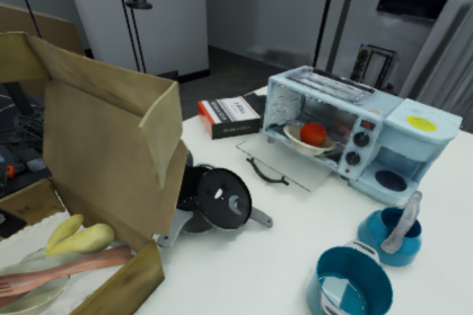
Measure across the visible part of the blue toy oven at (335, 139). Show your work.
Actual size ~ 45.8 cm
Edge pixels: (264, 116), (427, 169)
Size in pixels = sqrt((427 - 264)**2 + (169 - 116)**2) = 171 px
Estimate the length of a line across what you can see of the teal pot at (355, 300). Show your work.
Actual size ~ 13.4 cm
Edge pixels: (308, 307), (385, 272)
Size in pixels = sqrt((385 - 308)**2 + (307 - 272)**2) = 85 px
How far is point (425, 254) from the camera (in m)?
0.500
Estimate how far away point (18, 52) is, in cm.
30.9
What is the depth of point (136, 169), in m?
0.320
